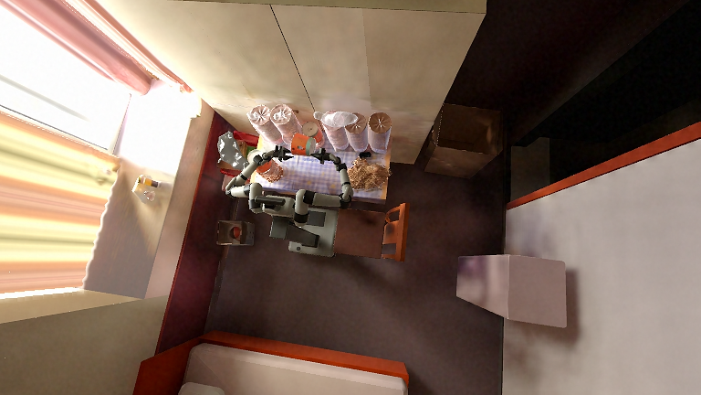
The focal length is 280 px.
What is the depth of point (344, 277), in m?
2.98
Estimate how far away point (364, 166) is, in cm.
240.1
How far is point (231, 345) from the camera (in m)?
2.64
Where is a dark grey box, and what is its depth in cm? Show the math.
Position in the image: (223, 235)
Edge pixels: (218, 233), (254, 233)
Apparent span = 254 - 218 = 36 px
True span ≈ 36.8 cm
Distance = focal length × true span / apparent span = 280 × 36.8 / 36 = 286.2 cm
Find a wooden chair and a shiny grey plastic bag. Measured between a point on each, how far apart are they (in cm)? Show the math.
Wooden chair: at (353, 225), depth ≈ 265.1 cm
Shiny grey plastic bag: at (230, 149), depth ≈ 271.1 cm
Difference across the image ≈ 138.1 cm
Depth difference = 271.1 - 265.1 = 6.0 cm
Total distance = √(difference across the image² + depth difference²) = √(138.1² + 6.0²) = 138.2 cm
